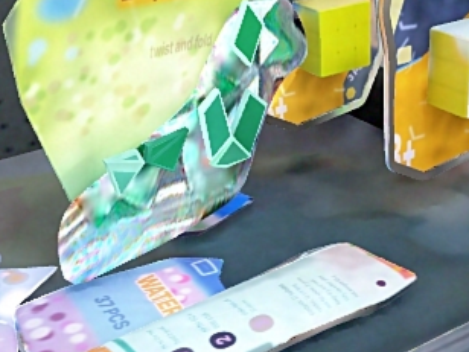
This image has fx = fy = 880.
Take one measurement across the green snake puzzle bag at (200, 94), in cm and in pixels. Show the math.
Physical size ≈ 19.3 cm
Edge pixels: (36, 135), (290, 72)
Apparent size = sqrt((290 - 36)^2 + (135 - 72)^2) = 262 px
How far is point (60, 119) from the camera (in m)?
0.581
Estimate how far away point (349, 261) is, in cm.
63.3
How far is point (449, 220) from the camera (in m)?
0.729
